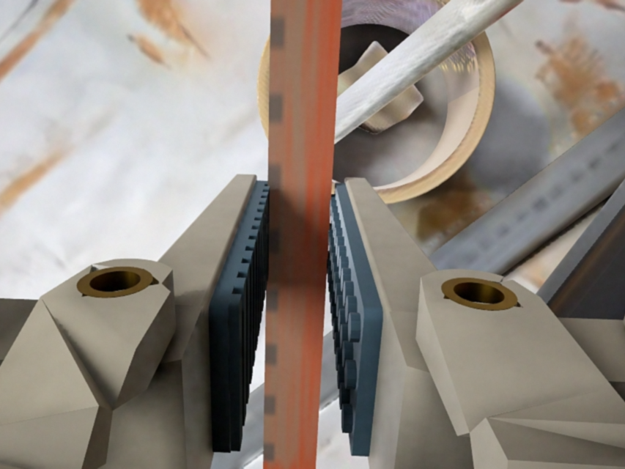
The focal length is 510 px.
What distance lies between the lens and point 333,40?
3.57 inches

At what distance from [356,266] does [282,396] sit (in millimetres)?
62

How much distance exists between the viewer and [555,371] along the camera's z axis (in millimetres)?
33

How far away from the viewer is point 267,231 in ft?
0.315

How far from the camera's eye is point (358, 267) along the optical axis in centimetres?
6.2

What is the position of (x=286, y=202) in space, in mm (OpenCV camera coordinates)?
(-5, -6, 100)

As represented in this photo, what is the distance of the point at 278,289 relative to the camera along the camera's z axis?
0.106 m

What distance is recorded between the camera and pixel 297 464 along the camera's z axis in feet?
0.393

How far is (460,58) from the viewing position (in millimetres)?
204

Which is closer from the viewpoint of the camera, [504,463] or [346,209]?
[504,463]

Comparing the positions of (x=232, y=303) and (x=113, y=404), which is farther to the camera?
(x=232, y=303)

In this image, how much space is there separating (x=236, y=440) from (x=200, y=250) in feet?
0.074

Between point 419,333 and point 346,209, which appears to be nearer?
point 419,333

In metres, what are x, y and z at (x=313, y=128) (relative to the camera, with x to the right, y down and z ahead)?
(0.000, -0.020, 0.095)

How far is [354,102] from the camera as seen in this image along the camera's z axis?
0.672 feet

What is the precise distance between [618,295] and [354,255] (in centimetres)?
13.4

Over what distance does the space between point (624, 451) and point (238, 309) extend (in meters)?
0.034
